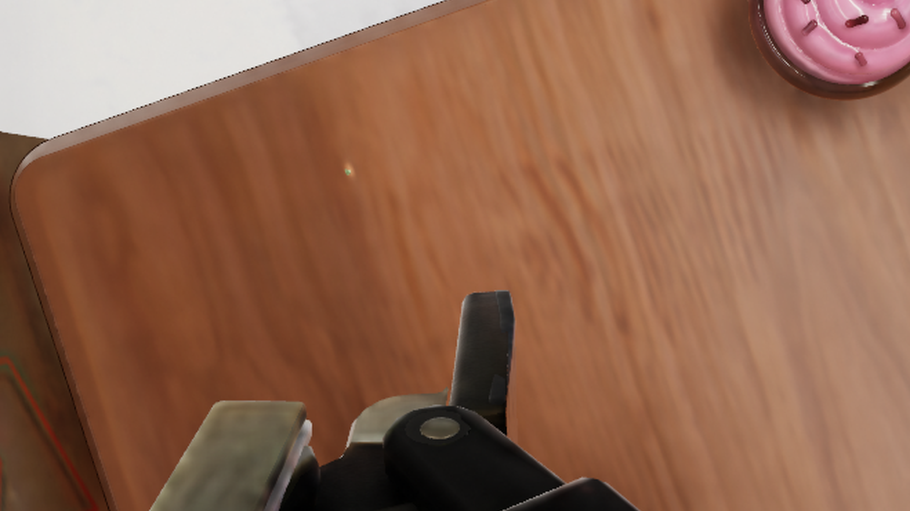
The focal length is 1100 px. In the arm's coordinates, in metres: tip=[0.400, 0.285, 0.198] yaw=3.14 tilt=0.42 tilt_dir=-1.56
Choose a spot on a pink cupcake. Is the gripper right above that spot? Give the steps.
Pink cupcake: pixel (825, 7)
Where the gripper would land: (658, 315)
Offset right in the picture ≈ 0.040 m
Offset up in the picture ≈ 0.075 m
Picture right, in the arm's axes = (cos(yaw), sin(yaw)) = (cos(3.14), sin(3.14)) = (-1.000, 0.002)
Picture up, in the arm's axes = (-sin(yaw), cos(yaw)) = (-0.002, -1.000)
Move = offset right * picture right + offset up * picture up = 0.040 * (-1.000, 0.002) + 0.075 * (-0.002, -1.000) = (-0.040, -0.075) m
New position = tip + move = (0.400, 0.285) + (-0.040, -0.075) = (0.360, 0.210) m
Distance to move = sqrt((-0.040)^2 + (-0.075)^2) = 0.085 m
Lined up (within 0.02 m)? 0.085 >= 0.02, so no
